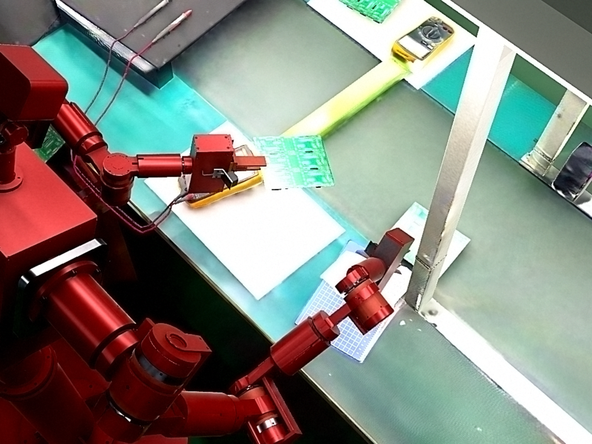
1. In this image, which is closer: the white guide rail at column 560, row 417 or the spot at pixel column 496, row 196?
The white guide rail at column 560, row 417
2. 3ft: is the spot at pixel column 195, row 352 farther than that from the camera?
Yes
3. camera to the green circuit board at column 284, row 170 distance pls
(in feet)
5.5ft
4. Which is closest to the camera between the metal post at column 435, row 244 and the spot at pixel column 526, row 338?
The metal post at column 435, row 244
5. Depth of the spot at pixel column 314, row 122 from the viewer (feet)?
6.3ft
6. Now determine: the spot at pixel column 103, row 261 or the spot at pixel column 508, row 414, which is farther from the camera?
The spot at pixel column 508, row 414
